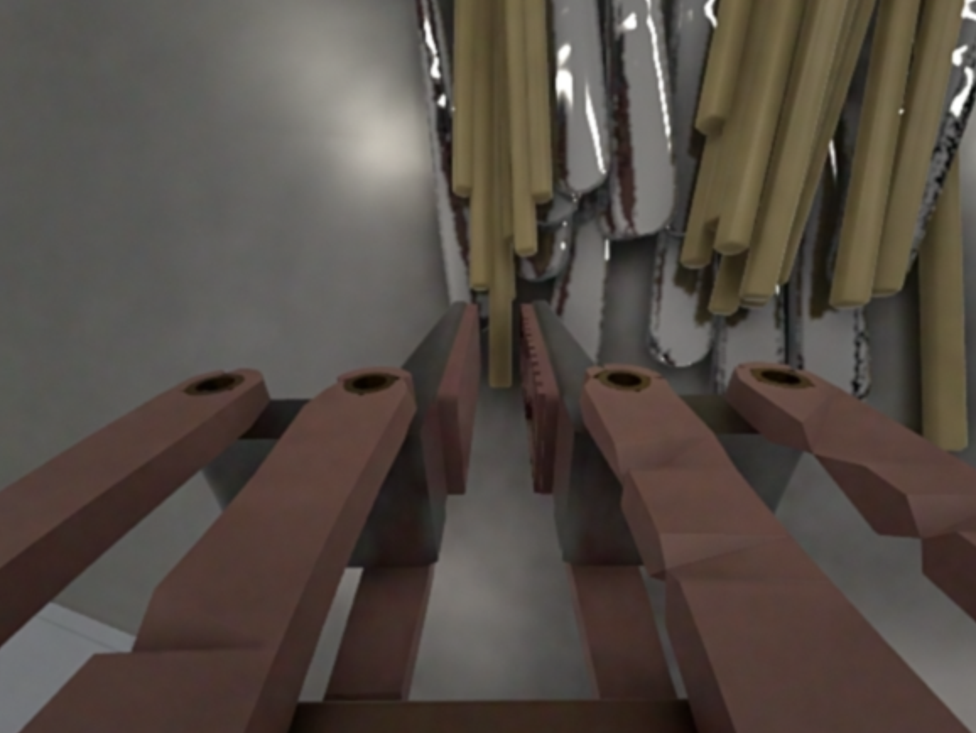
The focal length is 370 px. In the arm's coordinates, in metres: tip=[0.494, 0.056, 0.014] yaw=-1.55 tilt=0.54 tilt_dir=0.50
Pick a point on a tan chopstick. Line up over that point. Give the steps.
Tan chopstick: pixel (504, 282)
Spot straight below the gripper: (506, 343)
Offset right in the picture ≈ -0.001 m
Offset up in the picture ≈ 0.018 m
Picture right, in the arm's axes = (cos(yaw), sin(yaw)) = (cos(-1.55), sin(-1.55)) = (0.021, -1.000)
Picture up, in the arm's axes = (-sin(yaw), cos(yaw)) = (1.000, 0.021)
Move = offset right × picture right + offset up × picture up = -0.001 × (0.021, -1.000) + 0.018 × (1.000, 0.021) = (0.018, 0.001) m
Goal = tip + move = (0.494, 0.056) + (0.018, 0.001) = (0.512, 0.057) m
Distance to move = √(0.018² + 0.001²) = 0.018 m
Lined up before moving (within 0.02 m)? 0.018 < 0.02, so yes
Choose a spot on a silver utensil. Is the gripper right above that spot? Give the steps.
Silver utensil: pixel (634, 80)
Spot straight below the gripper: (506, 343)
Offset right in the picture ≈ 0.036 m
Offset up in the picture ≈ 0.065 m
Picture right, in the arm's axes = (cos(yaw), sin(yaw)) = (cos(-1.55), sin(-1.55)) = (0.021, -1.000)
Picture up, in the arm's axes = (-sin(yaw), cos(yaw)) = (1.000, 0.021)
Move = offset right × picture right + offset up × picture up = 0.036 × (0.021, -1.000) + 0.065 × (1.000, 0.021) = (0.066, -0.035) m
Goal = tip + move = (0.494, 0.056) + (0.066, -0.035) = (0.560, 0.021) m
Distance to move = √(0.066² + (-0.035)²) = 0.075 m
Lined up (within 0.02 m)? 0.075 ≥ 0.02, so no
